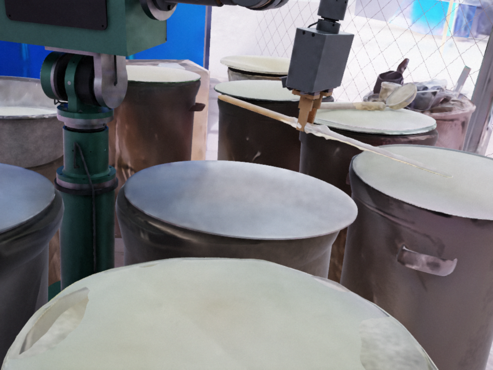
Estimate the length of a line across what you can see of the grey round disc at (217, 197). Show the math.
True span ≈ 39.0 cm
Endpoints: (123, 187), (357, 213)
Apparent span = √((357 − 123)² + (213 − 187)²) = 235 px
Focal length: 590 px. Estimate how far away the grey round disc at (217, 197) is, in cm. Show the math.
Distance from the camera = focal length × true span / apparent span = 590 × 39.0 / 235 = 97.9 cm
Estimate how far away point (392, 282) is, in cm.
119.1
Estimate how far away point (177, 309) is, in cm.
63.9
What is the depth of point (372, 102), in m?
1.705
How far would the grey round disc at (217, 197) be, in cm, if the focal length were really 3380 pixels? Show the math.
Distance from the camera = focal length × true span / apparent span = 3380 × 39.0 / 235 = 560.9 cm
